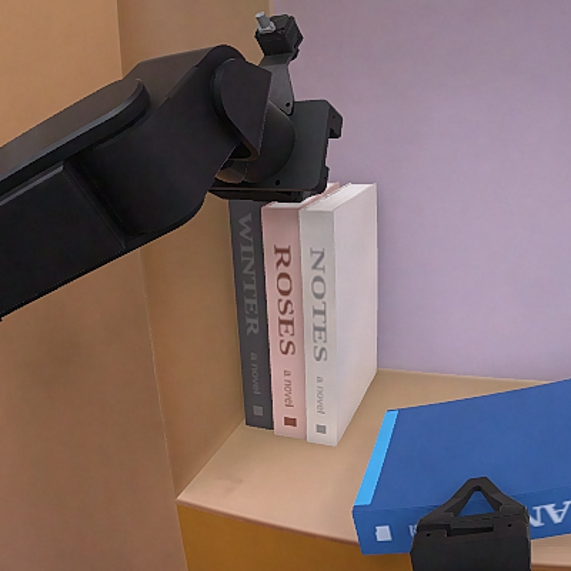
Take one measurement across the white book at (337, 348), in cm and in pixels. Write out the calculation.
Real size ≈ 24.9 cm
Opposite edges: (337, 190), (337, 443)
Apparent size = 443 − 190 = 253 px
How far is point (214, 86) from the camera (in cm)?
28.6
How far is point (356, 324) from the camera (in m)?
0.54
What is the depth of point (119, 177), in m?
0.27
